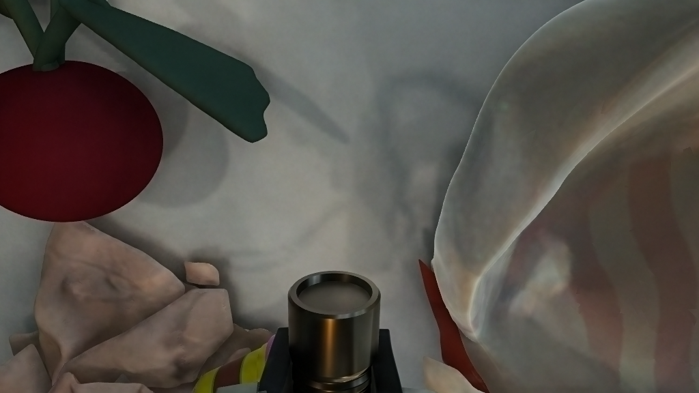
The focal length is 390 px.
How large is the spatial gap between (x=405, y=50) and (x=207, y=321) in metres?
0.18

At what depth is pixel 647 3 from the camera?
0.09 meters

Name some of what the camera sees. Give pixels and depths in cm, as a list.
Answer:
- red toy plant (93, 138): 14.8 cm

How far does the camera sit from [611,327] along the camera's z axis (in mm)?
212

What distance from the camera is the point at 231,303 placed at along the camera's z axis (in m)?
0.24

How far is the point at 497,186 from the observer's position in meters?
0.12

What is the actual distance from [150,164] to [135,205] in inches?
2.48

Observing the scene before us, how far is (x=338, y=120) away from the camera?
0.20 meters

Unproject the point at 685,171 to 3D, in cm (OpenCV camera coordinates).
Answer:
(15.6, -1.2, 18.1)

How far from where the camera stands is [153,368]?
0.728 feet

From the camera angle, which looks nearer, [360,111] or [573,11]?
[573,11]

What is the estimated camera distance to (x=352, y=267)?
0.22m

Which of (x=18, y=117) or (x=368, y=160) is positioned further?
(x=368, y=160)

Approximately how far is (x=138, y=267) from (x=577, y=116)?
0.22m

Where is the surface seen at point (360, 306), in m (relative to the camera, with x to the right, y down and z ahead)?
(0.003, 0.031, 0.109)

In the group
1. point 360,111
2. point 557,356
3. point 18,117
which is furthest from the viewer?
point 557,356

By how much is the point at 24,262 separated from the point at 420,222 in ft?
0.81

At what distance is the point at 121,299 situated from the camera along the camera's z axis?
228 millimetres
